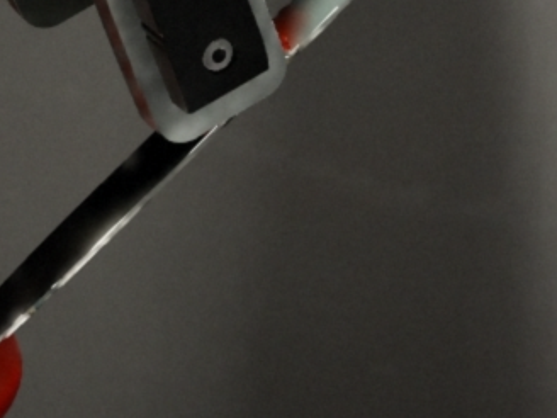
What depth would a depth sensor at the camera report for the red-handled knife at 55,267? Give it in metres.
0.54
What's the camera depth reading for the point at 342,33? Give it in metres.
1.94
depth of the point at 174,355
Give it in metres.
2.01
How much distance separates the camera from the point at 29,104? Give it in metres.
1.95
